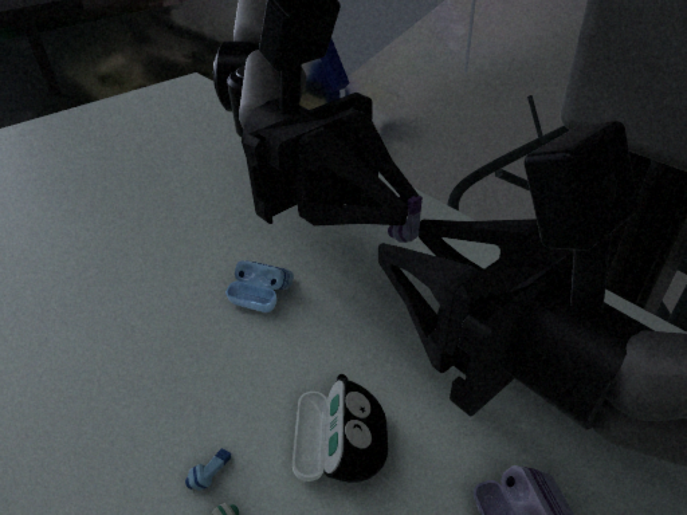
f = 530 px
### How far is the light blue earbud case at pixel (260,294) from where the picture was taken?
That's 48.6 cm.

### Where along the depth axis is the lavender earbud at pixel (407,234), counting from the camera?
Close to 33.0 cm.

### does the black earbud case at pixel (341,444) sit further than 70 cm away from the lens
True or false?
false

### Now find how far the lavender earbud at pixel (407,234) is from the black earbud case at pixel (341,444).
approx 14.0 cm

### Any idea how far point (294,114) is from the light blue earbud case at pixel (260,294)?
It's about 18.3 cm.

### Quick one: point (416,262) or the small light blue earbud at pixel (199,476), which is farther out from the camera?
I think the small light blue earbud at pixel (199,476).

